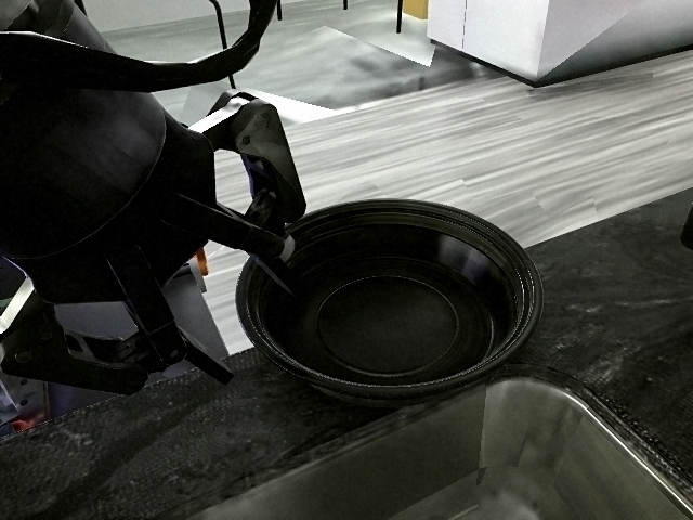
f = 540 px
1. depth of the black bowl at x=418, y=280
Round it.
About 15 in from the camera.
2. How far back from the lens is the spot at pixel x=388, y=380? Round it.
13 in, roughly.
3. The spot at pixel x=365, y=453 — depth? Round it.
Roughly 12 in.
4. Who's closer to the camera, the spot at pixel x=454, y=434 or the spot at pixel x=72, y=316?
The spot at pixel x=454, y=434, it seems.
